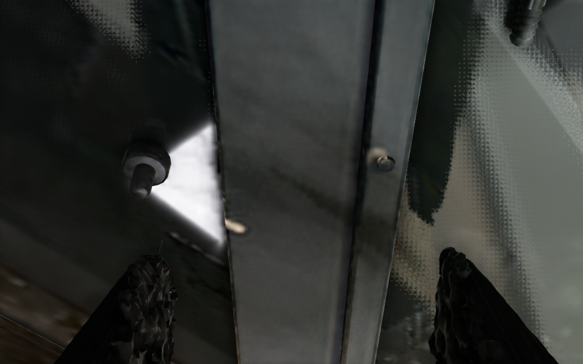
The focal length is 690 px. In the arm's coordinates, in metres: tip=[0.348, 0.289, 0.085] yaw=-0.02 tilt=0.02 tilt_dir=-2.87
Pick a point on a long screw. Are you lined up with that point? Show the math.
Long screw: pixel (523, 23)
Where the gripper would land: (302, 246)
Error right in the image ≈ 0.028 m
Error up in the image ≈ 0.046 m
Image right, in the arm's axes = (cos(yaw), sin(yaw)) = (cos(-0.02), sin(-0.02)) = (1.000, -0.020)
Image up, in the arm's axes = (-sin(yaw), cos(yaw)) = (0.020, 1.000)
Move = error right × image right + error up × image up = 0.028 × (1.000, -0.020) + 0.046 × (0.020, 1.000) = (0.029, 0.045) m
Goal = tip + move = (0.348, 0.289) + (0.029, 0.045) = (0.377, 0.334) m
Distance to move = √(0.029² + 0.045²) = 0.054 m
Lined up (within 0.02 m)? 0.054 ≥ 0.02, so no
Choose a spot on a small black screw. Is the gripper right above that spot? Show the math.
Small black screw: pixel (154, 165)
Where the gripper would land: (302, 246)
Error right in the image ≈ -0.022 m
Error up in the image ≈ 0.020 m
Image right, in the arm's axes = (cos(yaw), sin(yaw)) = (cos(-0.02), sin(-0.02)) = (1.000, -0.020)
Image up, in the arm's axes = (-sin(yaw), cos(yaw)) = (0.020, 1.000)
Move = error right × image right + error up × image up = -0.022 × (1.000, -0.020) + 0.020 × (0.020, 1.000) = (-0.022, 0.020) m
Goal = tip + move = (0.348, 0.289) + (-0.022, 0.020) = (0.326, 0.309) m
Distance to move = √((-0.022)² + 0.020²) = 0.030 m
Lined up (within 0.02 m)? 0.030 ≥ 0.02, so no
